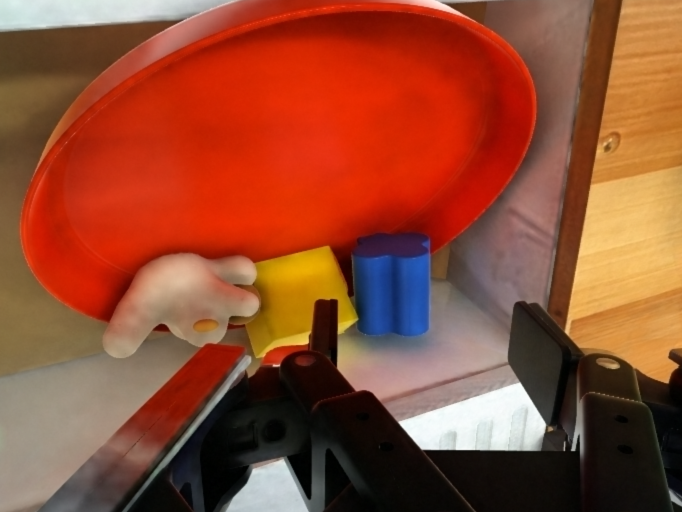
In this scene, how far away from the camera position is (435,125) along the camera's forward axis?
20.7 cm

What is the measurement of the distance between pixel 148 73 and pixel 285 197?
98 mm

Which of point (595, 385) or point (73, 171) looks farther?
point (73, 171)

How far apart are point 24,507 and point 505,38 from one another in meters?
0.25

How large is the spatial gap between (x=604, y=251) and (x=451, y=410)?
88mm

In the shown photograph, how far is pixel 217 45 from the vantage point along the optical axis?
0.467ft

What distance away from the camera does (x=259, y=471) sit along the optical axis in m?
0.19

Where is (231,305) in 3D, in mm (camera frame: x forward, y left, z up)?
(215, 44, -20)

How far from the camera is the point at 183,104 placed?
0.16 meters

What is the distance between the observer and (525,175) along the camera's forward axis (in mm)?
223

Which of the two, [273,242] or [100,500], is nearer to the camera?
[100,500]

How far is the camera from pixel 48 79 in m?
0.19

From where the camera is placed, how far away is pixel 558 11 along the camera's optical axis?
0.19 m

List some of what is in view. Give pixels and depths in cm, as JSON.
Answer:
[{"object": "toy", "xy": [200, 316], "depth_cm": 21.3}, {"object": "blue block", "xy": [382, 283], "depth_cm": 24.3}, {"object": "red orange dish", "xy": [223, 167], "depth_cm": 18.6}]

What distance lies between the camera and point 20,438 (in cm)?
21.4

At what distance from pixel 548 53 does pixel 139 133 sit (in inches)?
5.77

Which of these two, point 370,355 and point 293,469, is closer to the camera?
point 293,469

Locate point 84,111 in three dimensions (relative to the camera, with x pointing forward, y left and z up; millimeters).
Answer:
(125, 60, 34)
